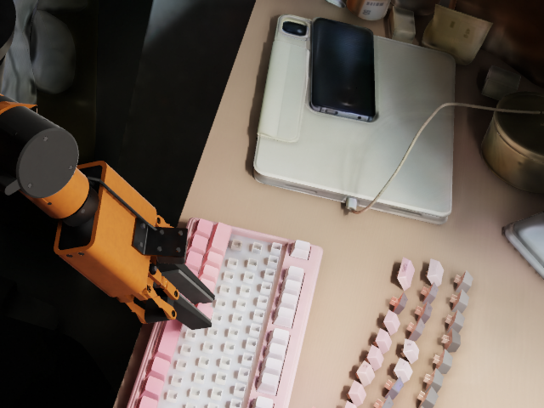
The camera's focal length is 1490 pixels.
depth of the gold jar located at (524,167)
Answer in metres. Leave out the unit.
=> 1.66
depth of the black smartphone located at (343,69)
Answer in metres. Leave out the unit.
=> 1.72
depth of point (378,150)
Answer in metres. Leave out the unit.
=> 1.65
depth of the white charging cable located at (350,202)
Answer in metres. Leave out the unit.
=> 1.59
